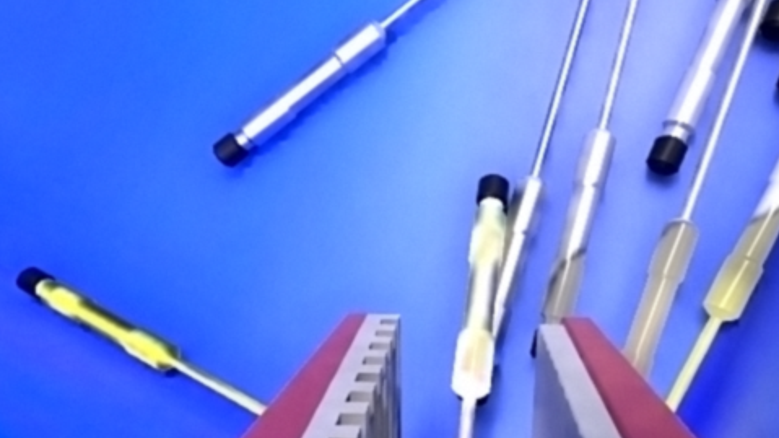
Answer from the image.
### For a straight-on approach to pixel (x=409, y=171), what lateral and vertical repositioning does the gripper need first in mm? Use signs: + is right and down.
[-12, -24]

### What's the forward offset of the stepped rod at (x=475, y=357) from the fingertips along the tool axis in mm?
15

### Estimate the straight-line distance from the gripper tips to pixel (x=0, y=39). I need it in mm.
151

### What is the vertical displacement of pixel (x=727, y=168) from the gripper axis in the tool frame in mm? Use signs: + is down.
-25

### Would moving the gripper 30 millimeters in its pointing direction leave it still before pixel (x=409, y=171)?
yep

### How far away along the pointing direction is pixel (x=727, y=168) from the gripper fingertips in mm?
38

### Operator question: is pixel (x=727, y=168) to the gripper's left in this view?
nope

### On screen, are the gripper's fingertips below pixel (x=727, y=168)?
yep

